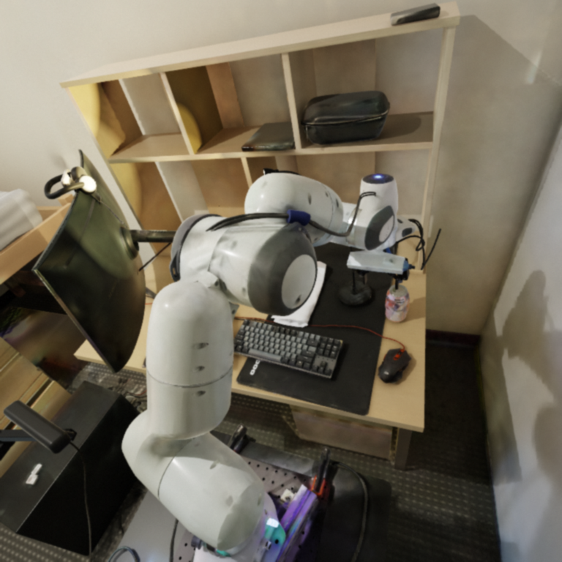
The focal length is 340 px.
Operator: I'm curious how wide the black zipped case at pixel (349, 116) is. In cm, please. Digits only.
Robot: 14
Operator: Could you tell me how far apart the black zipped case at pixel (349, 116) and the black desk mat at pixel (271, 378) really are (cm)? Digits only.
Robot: 80
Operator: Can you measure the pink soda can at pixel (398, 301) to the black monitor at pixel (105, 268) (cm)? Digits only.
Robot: 86
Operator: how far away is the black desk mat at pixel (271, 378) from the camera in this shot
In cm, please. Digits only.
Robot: 103
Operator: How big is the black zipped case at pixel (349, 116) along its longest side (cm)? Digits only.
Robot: 25
